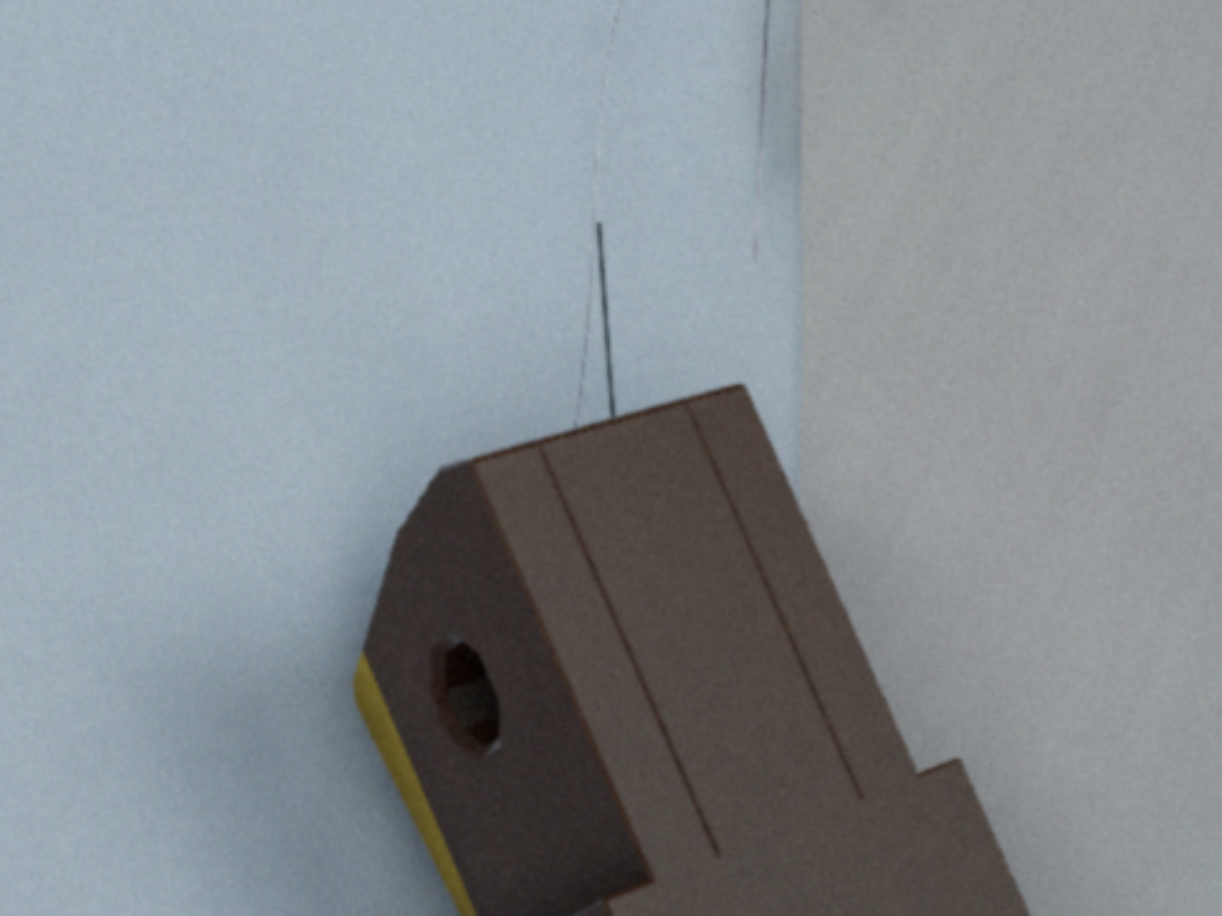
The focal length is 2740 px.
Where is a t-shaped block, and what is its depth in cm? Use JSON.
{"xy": [631, 727], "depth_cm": 18.6}
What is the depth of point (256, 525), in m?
0.213
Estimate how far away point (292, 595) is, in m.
0.213
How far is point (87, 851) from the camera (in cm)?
19.8
